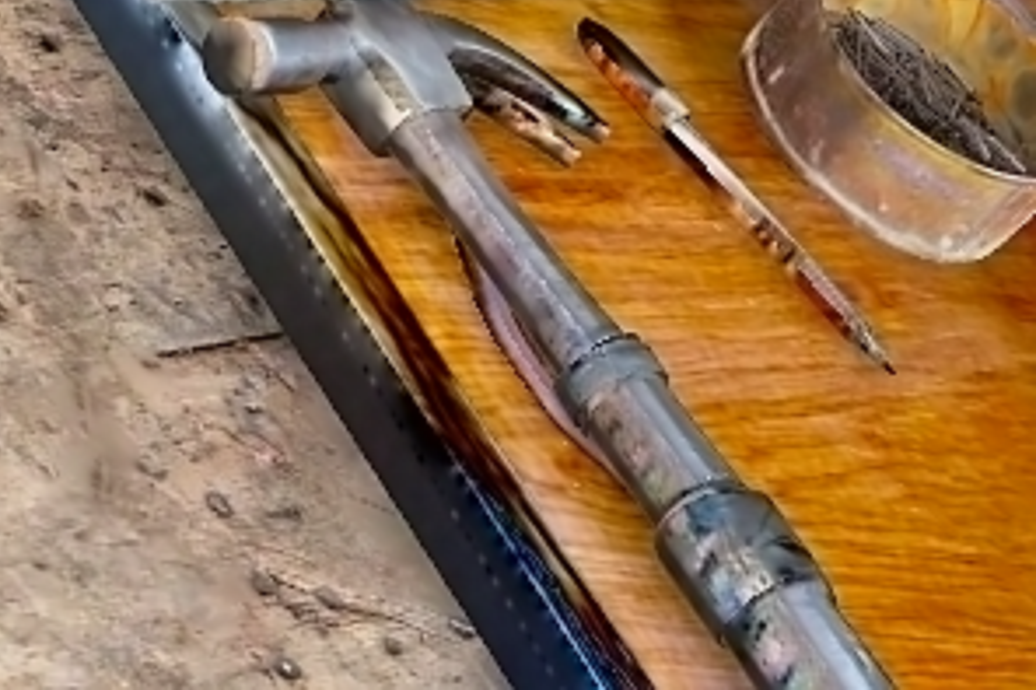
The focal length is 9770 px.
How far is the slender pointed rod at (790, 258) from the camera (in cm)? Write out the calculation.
True span: about 11.2 cm
Edges: (672, 126), (894, 374)
Span in pixels = sqrt((894 - 672)^2 + (374 - 126)^2) = 333 px
Distance = focal length * true span / span in pixels = 9770 * 11.2 / 333 = 328.6 cm
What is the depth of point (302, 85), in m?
3.17
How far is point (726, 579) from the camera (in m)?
3.08
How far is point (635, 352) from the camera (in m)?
3.13
